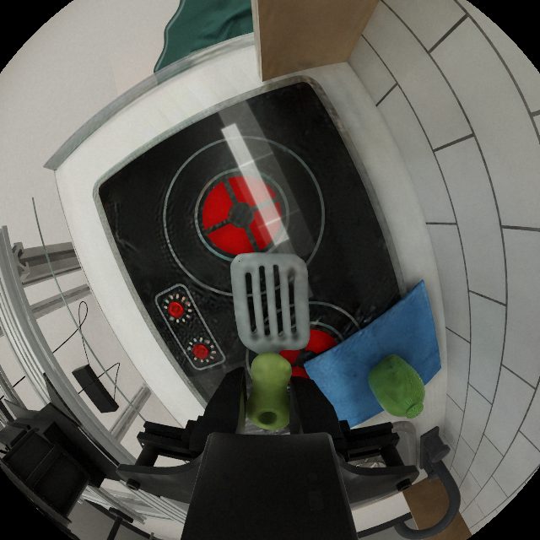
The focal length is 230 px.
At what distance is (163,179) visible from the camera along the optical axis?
13.7cm

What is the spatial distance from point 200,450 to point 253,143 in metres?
0.161

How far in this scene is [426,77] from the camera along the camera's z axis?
0.236ft

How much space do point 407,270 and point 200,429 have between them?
0.544 ft

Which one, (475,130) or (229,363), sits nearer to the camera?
(475,130)

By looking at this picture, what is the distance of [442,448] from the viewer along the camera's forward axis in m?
0.158

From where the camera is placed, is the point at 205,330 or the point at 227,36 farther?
the point at 227,36

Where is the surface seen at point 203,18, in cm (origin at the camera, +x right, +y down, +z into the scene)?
(-22.6, -85.8, 41.8)

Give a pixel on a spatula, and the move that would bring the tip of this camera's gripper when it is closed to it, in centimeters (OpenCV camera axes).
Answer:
(264, 400), offset (-0.2, 0.1, -1.2)

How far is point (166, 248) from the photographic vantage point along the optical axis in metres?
0.146

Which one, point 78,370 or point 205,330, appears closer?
point 205,330

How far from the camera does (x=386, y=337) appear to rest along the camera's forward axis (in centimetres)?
15.3

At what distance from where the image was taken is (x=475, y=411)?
12.4 centimetres

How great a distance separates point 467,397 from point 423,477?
277mm

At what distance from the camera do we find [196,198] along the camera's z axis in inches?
5.53

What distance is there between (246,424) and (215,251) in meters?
0.155

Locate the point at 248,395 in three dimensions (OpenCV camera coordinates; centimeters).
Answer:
(-1.8, 10.2, 16.8)

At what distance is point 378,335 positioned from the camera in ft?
0.499
